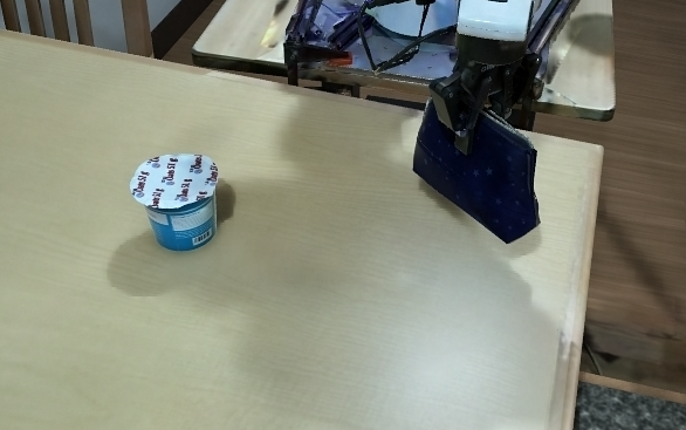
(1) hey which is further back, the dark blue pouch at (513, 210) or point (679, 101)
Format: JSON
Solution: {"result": "point (679, 101)"}
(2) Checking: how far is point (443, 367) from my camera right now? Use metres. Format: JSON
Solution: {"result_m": 0.841}
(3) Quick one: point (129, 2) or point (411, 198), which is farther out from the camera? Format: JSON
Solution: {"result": "point (129, 2)"}
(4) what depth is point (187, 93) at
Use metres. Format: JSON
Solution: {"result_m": 1.208}
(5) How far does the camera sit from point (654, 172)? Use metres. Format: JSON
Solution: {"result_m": 2.251}
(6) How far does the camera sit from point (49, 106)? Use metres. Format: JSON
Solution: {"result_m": 1.184}
